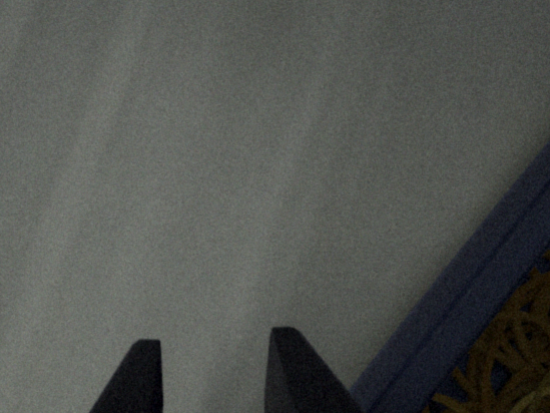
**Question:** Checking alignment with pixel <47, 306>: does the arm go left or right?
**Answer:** left

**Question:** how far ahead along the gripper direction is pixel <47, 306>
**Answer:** I'd say 7.0 cm.

